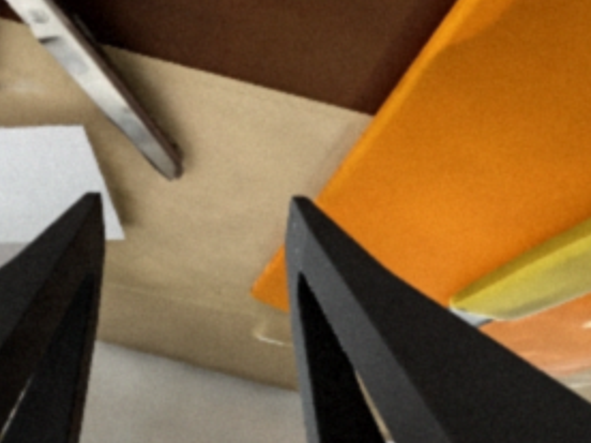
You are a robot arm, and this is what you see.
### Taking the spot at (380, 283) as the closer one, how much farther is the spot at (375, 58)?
88 millimetres

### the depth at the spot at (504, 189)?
214 millimetres

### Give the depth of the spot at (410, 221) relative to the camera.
236 millimetres

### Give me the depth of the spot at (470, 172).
207 millimetres

